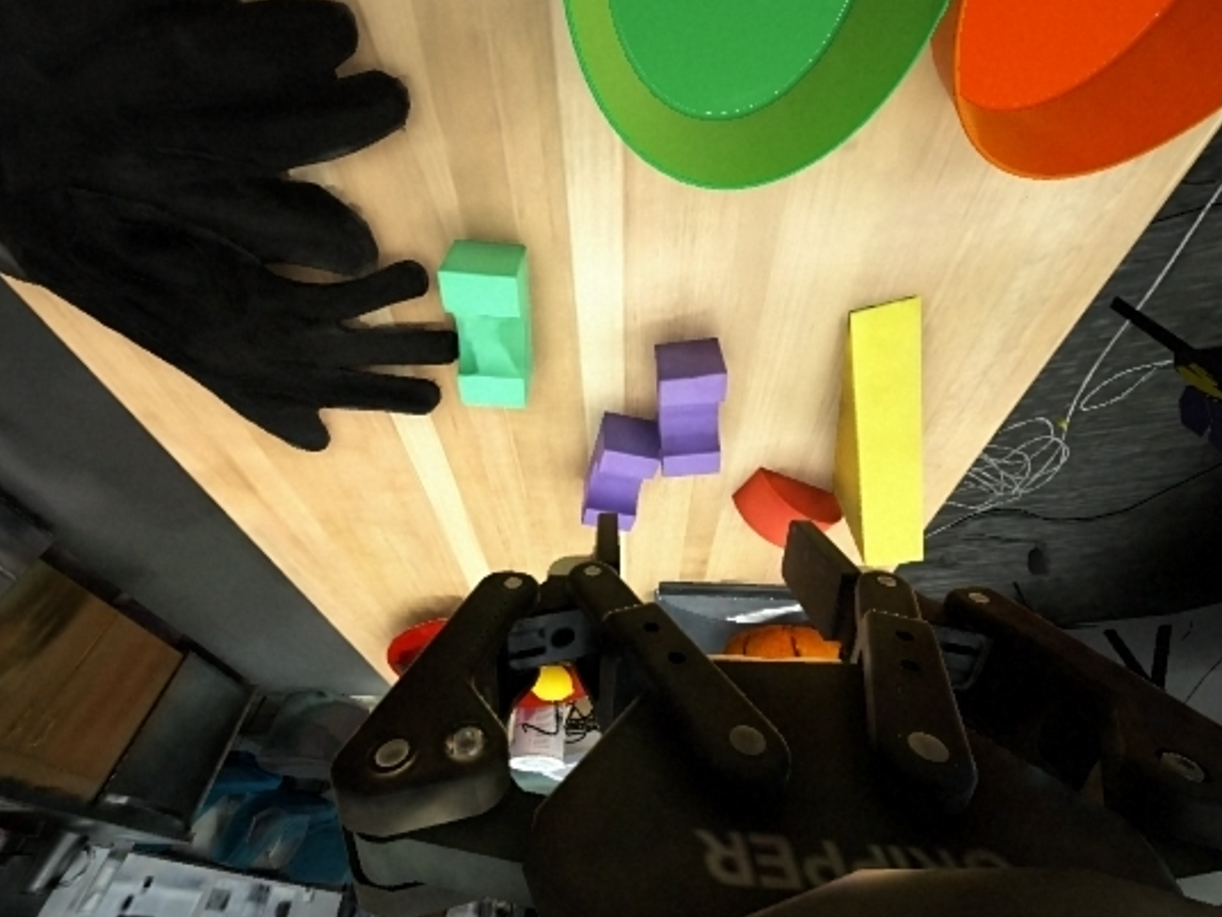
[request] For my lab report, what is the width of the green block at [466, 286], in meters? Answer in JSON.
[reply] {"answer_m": 0.04}
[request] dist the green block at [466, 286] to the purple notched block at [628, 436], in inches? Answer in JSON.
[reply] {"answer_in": 5}
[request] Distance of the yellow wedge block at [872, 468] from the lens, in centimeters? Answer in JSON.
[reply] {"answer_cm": 30}
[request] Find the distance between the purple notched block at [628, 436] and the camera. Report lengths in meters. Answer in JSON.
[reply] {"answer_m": 0.31}
